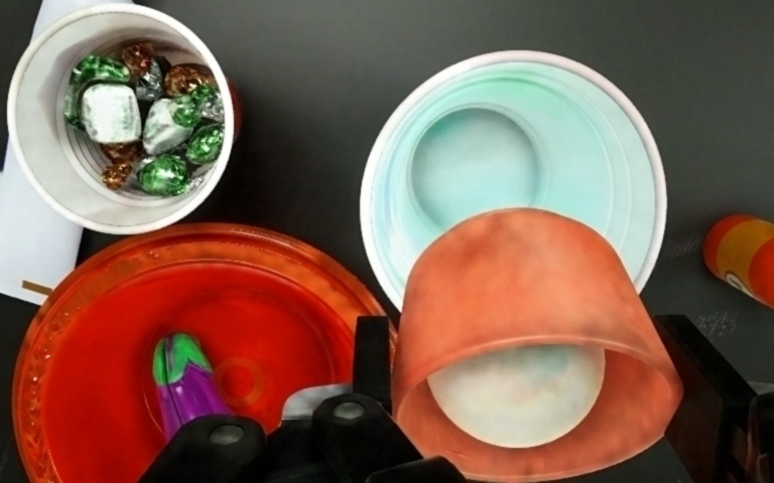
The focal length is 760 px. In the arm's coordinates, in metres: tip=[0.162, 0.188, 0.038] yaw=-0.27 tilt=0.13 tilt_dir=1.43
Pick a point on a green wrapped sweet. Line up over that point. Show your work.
Green wrapped sweet: pixel (182, 111)
Spot straight below the gripper: (504, 324)
Gap right in the picture: about -0.105 m
Gap up in the picture: about 0.049 m
Picture right, in the arm's axes = (cos(yaw), sin(yaw)) = (cos(-0.27), sin(-0.27)) = (0.964, -0.267)
Picture up, in the arm's axes = (-sin(yaw), cos(yaw)) = (0.267, 0.964)
Move = gap right * picture right + gap up * picture up = -0.105 * (0.964, -0.267) + 0.049 * (0.267, 0.964) = (-0.088, 0.075) m
Goal = tip + move = (0.162, 0.188) + (-0.088, 0.075) = (0.074, 0.263) m
Distance to move = sqrt((-0.088)^2 + 0.075^2) = 0.116 m
Lined up before moving (within 0.02 m)? 0.116 >= 0.02, so no
